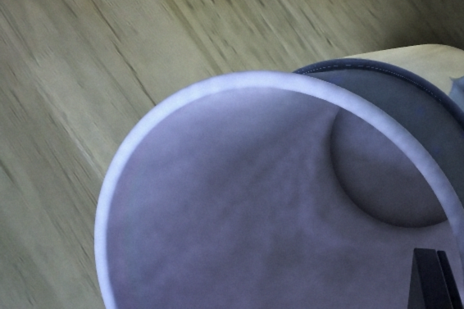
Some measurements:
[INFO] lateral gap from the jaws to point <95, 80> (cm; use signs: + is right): -16
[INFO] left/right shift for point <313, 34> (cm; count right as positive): -4
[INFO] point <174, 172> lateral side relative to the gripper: left
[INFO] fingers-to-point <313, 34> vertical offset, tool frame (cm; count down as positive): -3
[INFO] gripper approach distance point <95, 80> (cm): 23
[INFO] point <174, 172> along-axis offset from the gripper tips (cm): 3
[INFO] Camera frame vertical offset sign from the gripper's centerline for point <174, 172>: up
